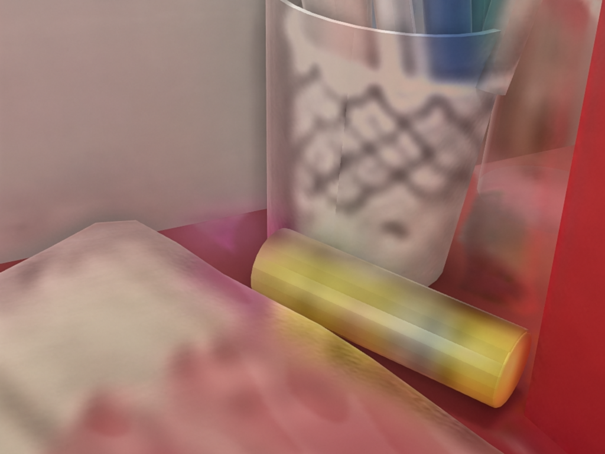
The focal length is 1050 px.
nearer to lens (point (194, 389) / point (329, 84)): Point (194, 389)
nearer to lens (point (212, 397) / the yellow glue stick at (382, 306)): Point (212, 397)
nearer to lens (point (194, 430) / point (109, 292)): Point (194, 430)
